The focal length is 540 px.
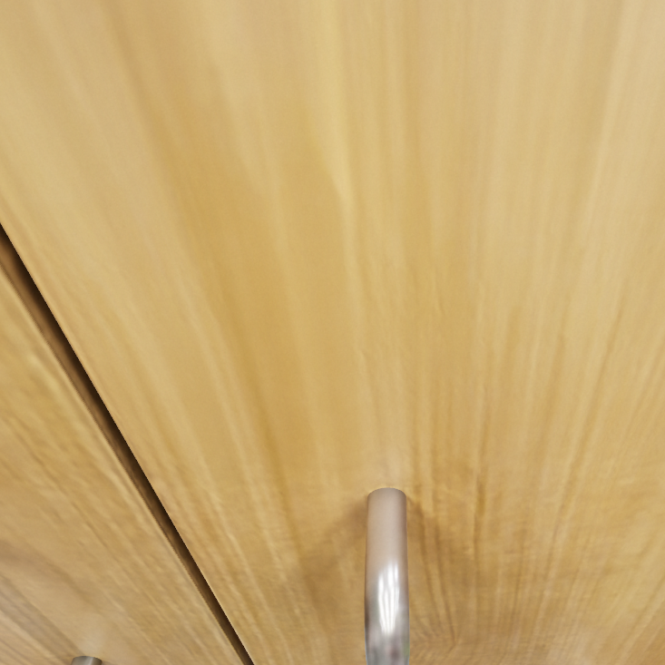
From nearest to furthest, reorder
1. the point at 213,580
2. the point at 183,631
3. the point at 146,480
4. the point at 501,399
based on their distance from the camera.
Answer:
1. the point at 501,399
2. the point at 146,480
3. the point at 213,580
4. the point at 183,631

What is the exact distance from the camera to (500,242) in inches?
3.18

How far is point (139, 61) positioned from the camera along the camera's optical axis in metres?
0.071

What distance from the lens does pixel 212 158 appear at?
0.078 meters

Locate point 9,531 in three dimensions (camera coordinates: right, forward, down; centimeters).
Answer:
(-7.7, 14.5, 4.9)

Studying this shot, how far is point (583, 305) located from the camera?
0.086 m

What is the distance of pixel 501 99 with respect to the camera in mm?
68

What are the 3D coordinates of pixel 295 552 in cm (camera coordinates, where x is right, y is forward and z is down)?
(-0.9, 14.5, 5.9)

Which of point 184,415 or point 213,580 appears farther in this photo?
point 213,580

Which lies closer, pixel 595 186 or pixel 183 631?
pixel 595 186

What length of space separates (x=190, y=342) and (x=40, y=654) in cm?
16.4

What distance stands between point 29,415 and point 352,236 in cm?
7.6

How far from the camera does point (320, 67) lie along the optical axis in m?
0.069

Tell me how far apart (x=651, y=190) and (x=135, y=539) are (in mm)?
140

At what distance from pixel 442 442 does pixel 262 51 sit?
3.08 inches

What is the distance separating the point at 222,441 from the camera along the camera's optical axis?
0.116 meters

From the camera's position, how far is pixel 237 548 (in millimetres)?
145

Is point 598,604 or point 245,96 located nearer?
point 245,96

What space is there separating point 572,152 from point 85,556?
15.1 cm

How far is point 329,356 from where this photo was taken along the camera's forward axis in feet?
0.324

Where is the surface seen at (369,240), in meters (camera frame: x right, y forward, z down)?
(0.006, 0.083, -0.014)

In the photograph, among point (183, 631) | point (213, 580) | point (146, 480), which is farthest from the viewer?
point (183, 631)

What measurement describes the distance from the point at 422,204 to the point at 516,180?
14 millimetres
